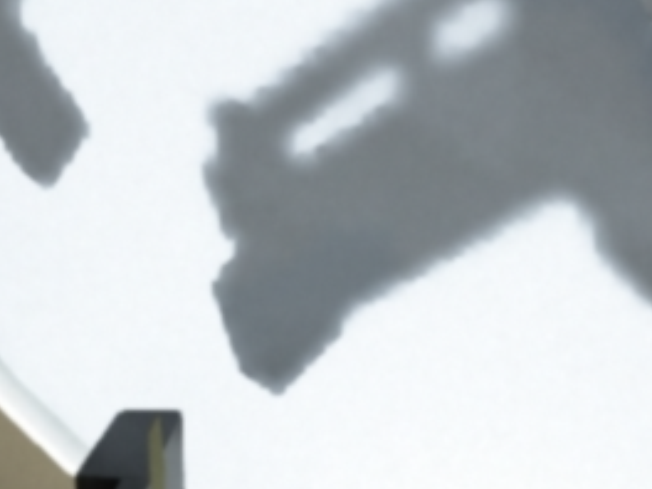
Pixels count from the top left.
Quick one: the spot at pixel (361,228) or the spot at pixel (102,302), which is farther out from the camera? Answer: the spot at pixel (102,302)
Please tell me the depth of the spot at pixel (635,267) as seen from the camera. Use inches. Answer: 6.6 inches
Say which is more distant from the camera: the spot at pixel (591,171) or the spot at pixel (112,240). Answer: the spot at pixel (112,240)
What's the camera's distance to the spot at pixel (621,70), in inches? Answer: 6.2 inches
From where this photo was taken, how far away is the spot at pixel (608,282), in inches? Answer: 6.8 inches
